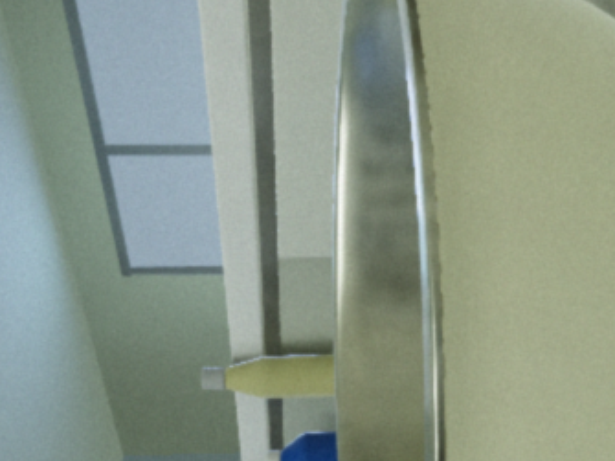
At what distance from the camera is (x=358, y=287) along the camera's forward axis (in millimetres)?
263

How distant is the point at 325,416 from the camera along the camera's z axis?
35.01 inches

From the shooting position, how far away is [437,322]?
0.077 meters

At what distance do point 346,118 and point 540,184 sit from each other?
0.151 meters

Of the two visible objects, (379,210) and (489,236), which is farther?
(379,210)

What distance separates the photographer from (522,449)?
0.292ft

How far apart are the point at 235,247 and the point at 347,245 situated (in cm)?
45.5

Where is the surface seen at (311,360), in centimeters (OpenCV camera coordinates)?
(0.5, 14.9, 78.0)

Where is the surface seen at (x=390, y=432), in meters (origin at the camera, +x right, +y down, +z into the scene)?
(0.030, 0.073, 0.244)

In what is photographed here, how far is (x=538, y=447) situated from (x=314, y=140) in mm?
570

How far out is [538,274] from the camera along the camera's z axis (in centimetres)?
9.2

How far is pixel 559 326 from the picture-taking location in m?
0.091

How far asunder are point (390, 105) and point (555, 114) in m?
0.134

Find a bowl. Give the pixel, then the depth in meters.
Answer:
(566, 182), 0.097 meters

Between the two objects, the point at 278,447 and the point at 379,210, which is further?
the point at 278,447

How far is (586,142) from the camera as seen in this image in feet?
0.331

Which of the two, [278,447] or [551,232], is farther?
[278,447]

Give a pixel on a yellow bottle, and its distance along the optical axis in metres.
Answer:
[296,379], 0.768 metres

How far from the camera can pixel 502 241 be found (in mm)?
91
